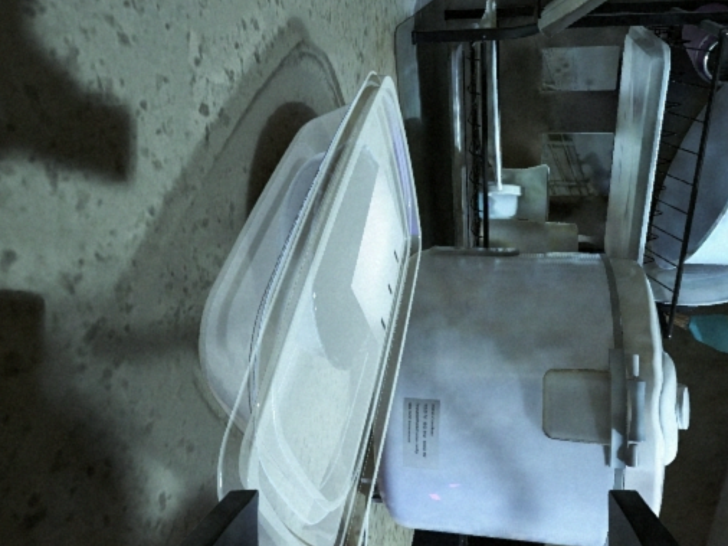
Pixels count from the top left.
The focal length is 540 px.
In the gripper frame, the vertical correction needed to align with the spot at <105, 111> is 11.5 centimetres up.
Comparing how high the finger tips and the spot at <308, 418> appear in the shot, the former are lower.
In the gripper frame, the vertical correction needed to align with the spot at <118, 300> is 5.2 centimetres up.
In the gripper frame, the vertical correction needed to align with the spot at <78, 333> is 4.3 centimetres up.
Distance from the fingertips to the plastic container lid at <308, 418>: 9.3 centimetres.
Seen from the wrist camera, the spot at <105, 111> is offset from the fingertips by 11.0 centimetres left.
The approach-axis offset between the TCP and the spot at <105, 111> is 3.2 centimetres.
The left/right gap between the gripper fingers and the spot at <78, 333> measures 11.3 centimetres left.
